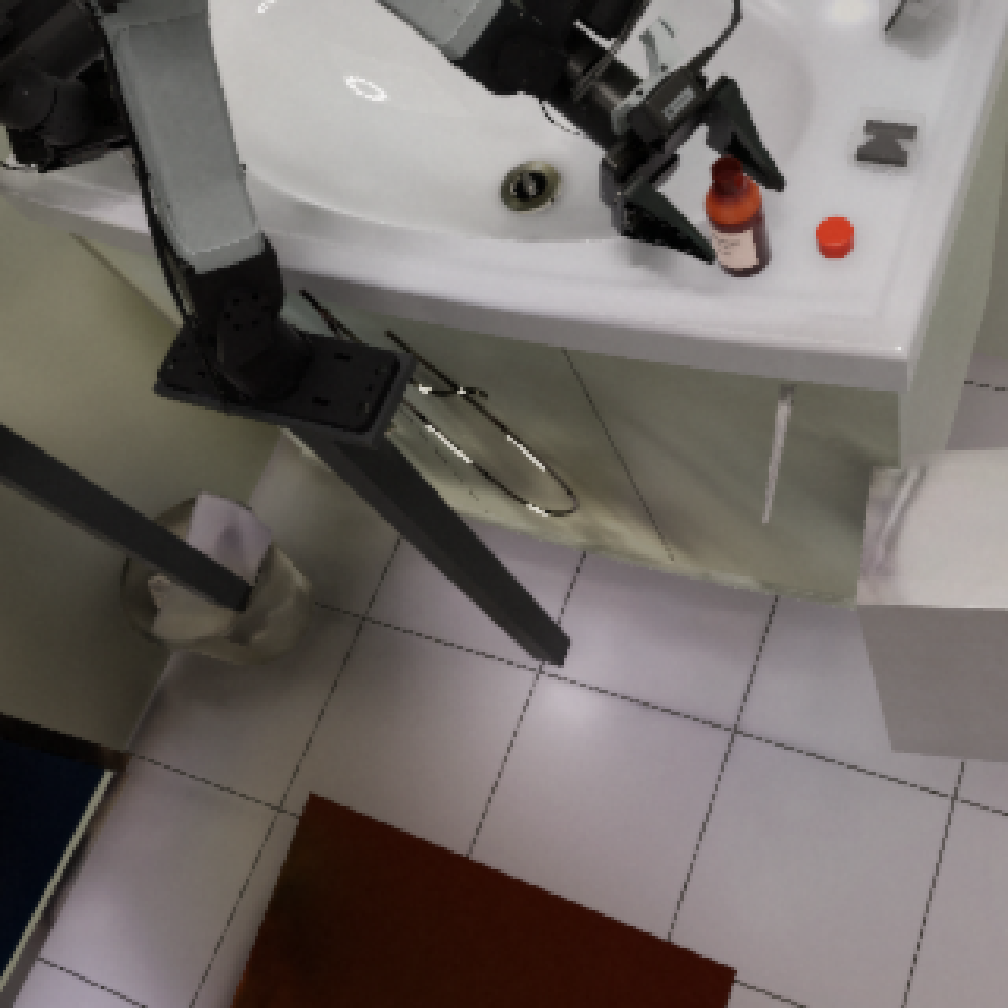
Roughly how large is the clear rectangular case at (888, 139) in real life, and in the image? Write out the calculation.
Physical size ≈ 5.3 cm
Edges: (850, 134), (919, 144)
Apparent size = √((919 − 850)² + (144 − 134)²) = 70 px
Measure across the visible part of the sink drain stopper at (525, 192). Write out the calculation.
Physical size ≈ 6.3 cm
Edges: (507, 210), (551, 167)
Apparent size = √((551 − 507)² + (210 − 167)²) = 62 px
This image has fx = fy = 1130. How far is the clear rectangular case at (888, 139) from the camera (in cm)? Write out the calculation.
Depth = focal length × physical size ÷ apparent size = 1130 × 5.3 ÷ 70 = 85.6 cm
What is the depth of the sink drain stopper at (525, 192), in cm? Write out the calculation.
Depth = focal length × physical size ÷ apparent size = 1130 × 6.3 ÷ 62 = 114.8 cm
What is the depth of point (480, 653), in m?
1.62
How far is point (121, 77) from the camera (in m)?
0.65
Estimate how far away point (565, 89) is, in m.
0.81
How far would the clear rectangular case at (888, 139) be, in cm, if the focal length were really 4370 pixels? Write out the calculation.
Depth = focal length × physical size ÷ apparent size = 4370 × 5.3 ÷ 70 = 330.9 cm
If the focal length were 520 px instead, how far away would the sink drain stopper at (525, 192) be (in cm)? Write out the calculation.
Depth = focal length × physical size ÷ apparent size = 520 × 6.3 ÷ 62 = 52.8 cm
